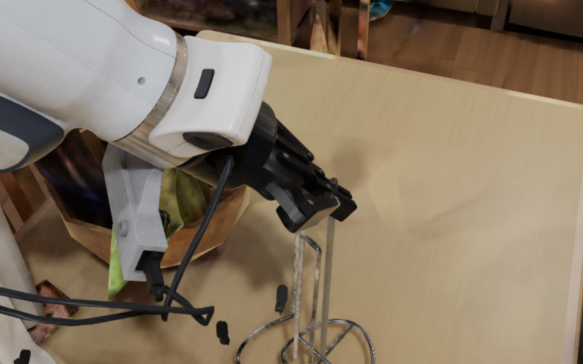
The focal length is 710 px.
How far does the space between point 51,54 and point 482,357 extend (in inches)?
24.38

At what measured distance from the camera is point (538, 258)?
0.937m

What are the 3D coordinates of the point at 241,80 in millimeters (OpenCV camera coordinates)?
(-31, -63, 440)

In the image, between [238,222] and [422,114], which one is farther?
[422,114]

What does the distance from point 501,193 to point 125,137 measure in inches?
27.85

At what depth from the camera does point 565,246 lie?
3.125 ft

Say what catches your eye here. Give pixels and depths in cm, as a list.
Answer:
- paper towel holder (294, 313): 81.5 cm

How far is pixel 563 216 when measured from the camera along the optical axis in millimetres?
994

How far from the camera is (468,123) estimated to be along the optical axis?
1155mm

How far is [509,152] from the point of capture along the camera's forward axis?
1.100 meters

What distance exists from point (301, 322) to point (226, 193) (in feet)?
0.709

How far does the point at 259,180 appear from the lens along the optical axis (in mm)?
524

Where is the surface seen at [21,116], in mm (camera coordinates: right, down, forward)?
(-166, -41, 448)

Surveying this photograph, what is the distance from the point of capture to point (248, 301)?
2.940 ft

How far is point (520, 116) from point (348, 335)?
0.535 meters

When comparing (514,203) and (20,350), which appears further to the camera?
(514,203)

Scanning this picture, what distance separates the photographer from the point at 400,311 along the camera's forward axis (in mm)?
878
